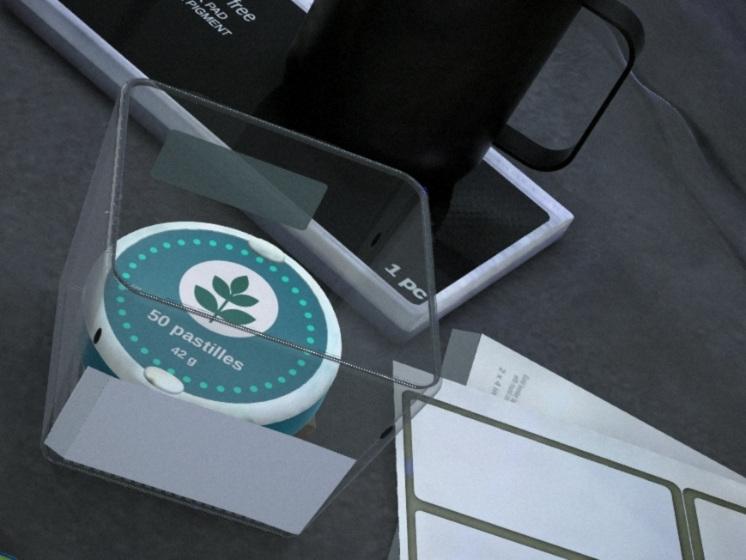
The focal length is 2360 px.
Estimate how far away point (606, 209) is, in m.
0.913
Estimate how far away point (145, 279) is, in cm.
68.4
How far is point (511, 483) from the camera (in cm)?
75.2
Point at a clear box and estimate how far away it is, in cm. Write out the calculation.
Pixel: (172, 426)
Endpoints: (67, 260), (441, 379)
Size in the image = sqrt((441 - 67)^2 + (379 - 260)^2) = 392 px
Real size ≈ 11.6 cm
Depth = focal length * real size / size in the image = 2360 * 11.6 / 392 = 69.8 cm
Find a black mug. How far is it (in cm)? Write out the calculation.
Pixel: (481, 8)
Endpoints: (291, 44), (644, 44)
Size in the image = 644 - 291 = 353 px
Real size ≈ 12.2 cm
Depth = focal length * real size / size in the image = 2360 * 12.2 / 353 = 81.6 cm
